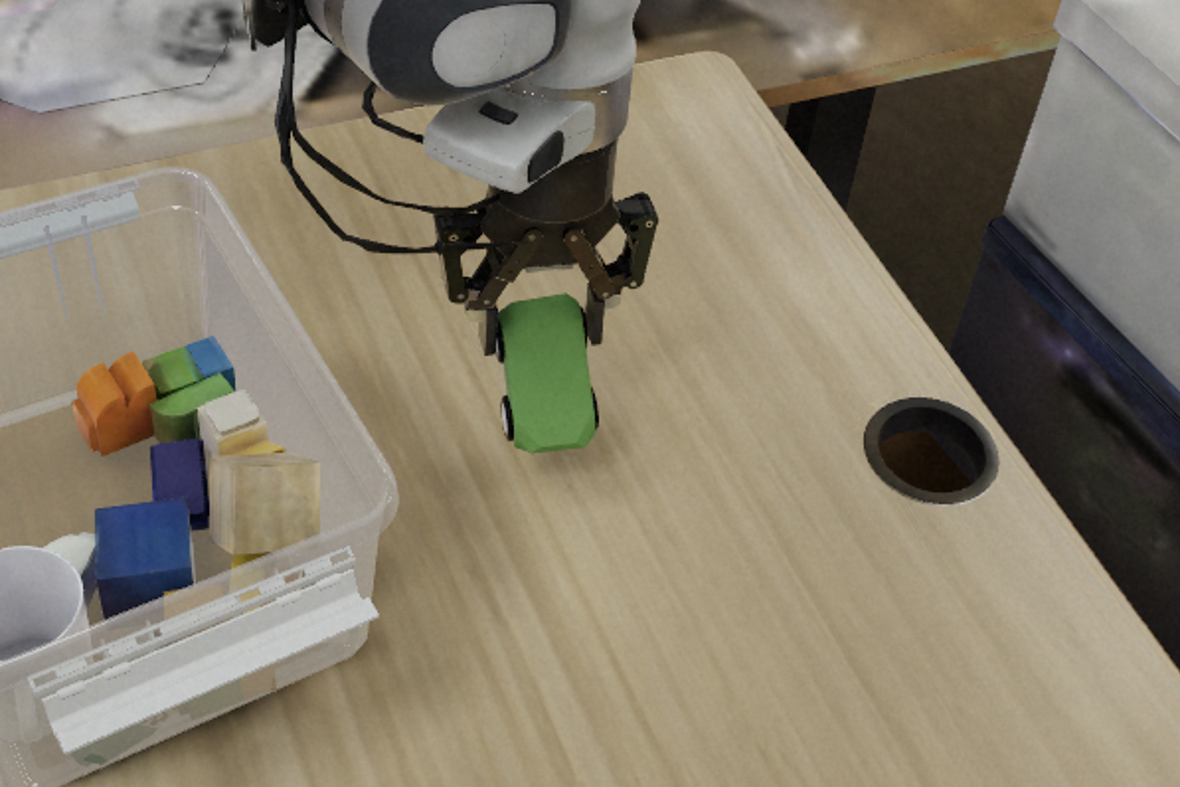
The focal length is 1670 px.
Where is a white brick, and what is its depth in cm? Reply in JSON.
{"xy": [246, 428], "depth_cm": 103.6}
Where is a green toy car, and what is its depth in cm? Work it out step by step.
Location: (530, 345)
Endpoints: (535, 298), (554, 450)
Span in pixels = √((554 − 535)² + (450 − 298)²) = 153 px
True span ≈ 9.7 cm
Depth = focal length × true span / span in pixels = 1670 × 9.7 / 153 = 105.9 cm
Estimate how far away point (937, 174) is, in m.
2.699
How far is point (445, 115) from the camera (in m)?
0.918
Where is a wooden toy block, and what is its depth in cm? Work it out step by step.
Location: (253, 489)
Endpoints: (209, 504), (319, 504)
Span in pixels = 319 − 209 = 110 px
True span ≈ 6.7 cm
Depth = focal length × true span / span in pixels = 1670 × 6.7 / 110 = 101.7 cm
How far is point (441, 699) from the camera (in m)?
0.968
